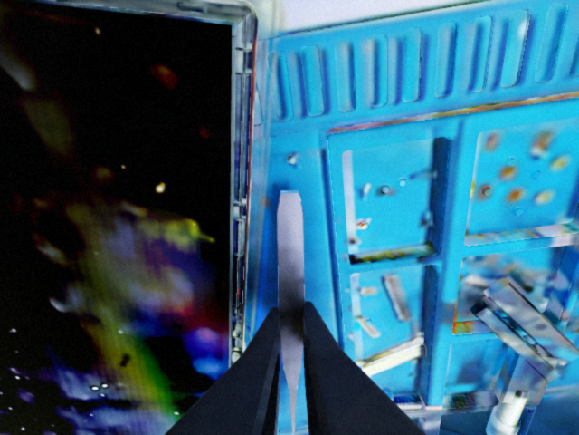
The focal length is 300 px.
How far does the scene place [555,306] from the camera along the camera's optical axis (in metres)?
0.115

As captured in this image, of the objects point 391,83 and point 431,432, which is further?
point 431,432

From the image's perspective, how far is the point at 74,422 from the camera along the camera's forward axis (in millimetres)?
140

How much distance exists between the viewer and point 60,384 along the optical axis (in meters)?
0.127

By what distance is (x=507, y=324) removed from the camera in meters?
0.109

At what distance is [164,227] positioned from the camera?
9.2 centimetres

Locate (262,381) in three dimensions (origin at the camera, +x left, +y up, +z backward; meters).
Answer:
(0.006, -0.036, -0.065)

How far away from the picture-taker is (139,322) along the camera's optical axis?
111 millimetres

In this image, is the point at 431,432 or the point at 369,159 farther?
the point at 431,432

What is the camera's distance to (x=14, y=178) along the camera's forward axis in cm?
8.6

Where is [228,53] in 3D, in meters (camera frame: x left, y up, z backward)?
(0.015, 0.039, -0.071)

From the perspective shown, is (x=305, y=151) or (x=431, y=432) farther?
(x=431, y=432)

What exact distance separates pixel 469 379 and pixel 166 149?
16.3 cm

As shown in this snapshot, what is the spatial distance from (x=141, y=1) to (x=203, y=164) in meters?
0.040

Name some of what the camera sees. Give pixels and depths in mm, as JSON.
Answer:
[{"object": "small white strip", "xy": [393, 358], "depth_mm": 128}]

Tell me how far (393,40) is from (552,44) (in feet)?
0.142

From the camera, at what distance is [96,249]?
0.096 meters
